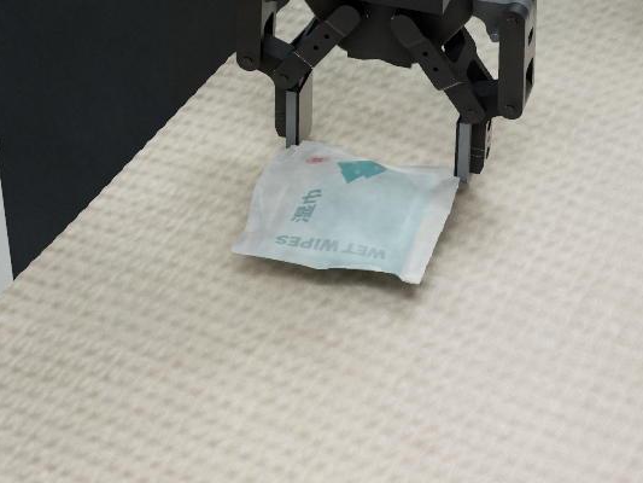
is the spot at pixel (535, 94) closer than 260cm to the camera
Yes.

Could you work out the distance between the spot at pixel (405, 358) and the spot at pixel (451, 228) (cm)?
Approximately 9.5cm.

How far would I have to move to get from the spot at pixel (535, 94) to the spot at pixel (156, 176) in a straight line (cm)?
20.2cm

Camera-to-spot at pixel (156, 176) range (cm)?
About 111.9cm.

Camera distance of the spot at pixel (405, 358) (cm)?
It's about 101.3cm away.

